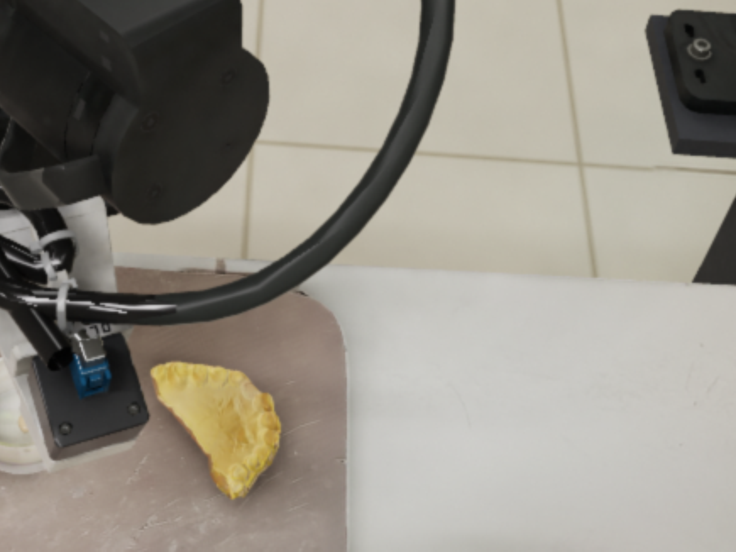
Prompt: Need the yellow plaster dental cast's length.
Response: About 54 mm, I think.

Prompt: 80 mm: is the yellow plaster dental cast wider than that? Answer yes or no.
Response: No

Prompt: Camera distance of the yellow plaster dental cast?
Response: I'd estimate 600 mm.

